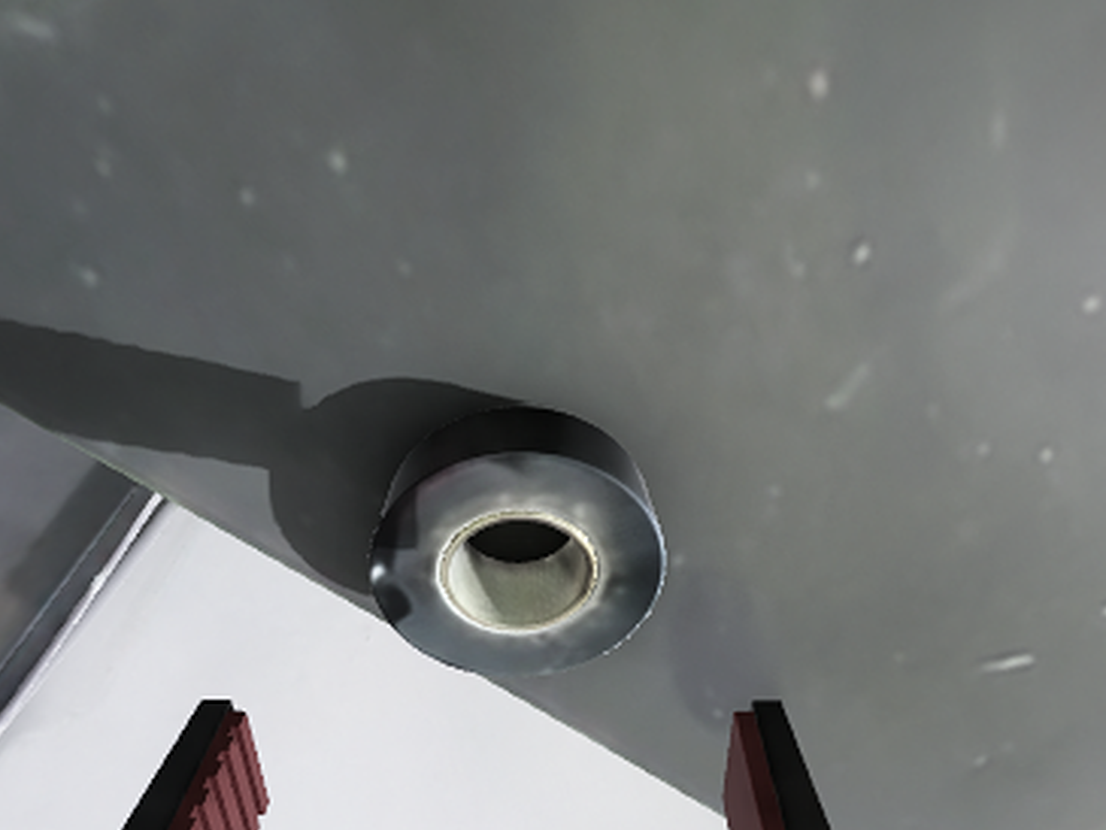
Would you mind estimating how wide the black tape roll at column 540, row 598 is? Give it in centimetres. 6.1 cm
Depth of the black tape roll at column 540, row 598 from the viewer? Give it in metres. 0.172 m
